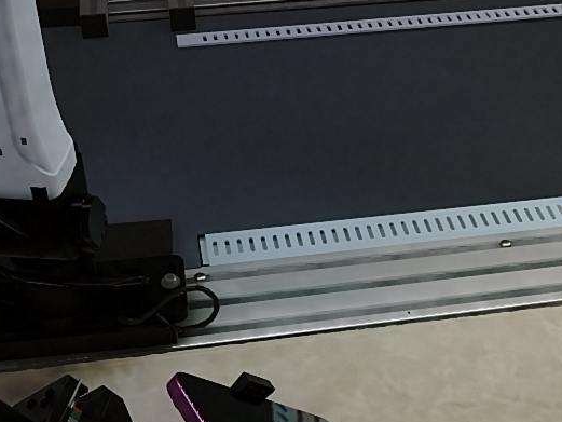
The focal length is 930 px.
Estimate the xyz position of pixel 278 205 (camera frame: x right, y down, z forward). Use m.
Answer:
(-0.002, -0.005, 0.879)

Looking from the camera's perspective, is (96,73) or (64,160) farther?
(96,73)

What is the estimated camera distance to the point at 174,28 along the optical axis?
1120 millimetres

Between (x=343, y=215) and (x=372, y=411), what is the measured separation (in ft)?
0.744

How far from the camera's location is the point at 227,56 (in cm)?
108.4

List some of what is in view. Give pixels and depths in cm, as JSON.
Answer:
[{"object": "black phone stand", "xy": [248, 383], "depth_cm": 48.8}]

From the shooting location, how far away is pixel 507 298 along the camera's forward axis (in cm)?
78.6

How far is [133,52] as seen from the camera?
1091 millimetres

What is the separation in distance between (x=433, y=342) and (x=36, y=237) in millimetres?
319

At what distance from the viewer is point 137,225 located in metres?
0.837

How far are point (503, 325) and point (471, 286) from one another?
51 millimetres

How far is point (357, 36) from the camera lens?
111.9 cm

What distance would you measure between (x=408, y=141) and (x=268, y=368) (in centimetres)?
33.0

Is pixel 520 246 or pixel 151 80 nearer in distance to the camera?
pixel 520 246

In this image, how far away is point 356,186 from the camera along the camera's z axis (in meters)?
0.901

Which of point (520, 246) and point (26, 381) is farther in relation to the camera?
point (520, 246)

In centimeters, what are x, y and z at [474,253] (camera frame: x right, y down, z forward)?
(17.2, 3.8, 82.6)

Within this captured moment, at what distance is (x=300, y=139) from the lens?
0.959 meters
